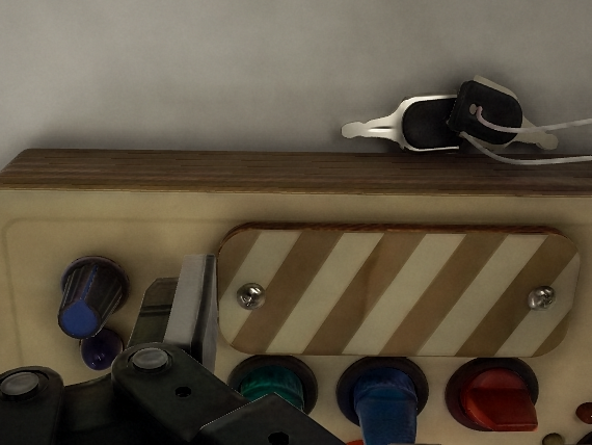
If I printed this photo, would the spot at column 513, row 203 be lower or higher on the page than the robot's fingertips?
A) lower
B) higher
B
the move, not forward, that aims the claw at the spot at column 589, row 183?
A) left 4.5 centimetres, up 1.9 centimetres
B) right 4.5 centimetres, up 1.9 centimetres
B
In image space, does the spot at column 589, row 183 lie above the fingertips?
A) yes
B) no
A
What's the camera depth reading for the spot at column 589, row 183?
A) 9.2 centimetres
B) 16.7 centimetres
B
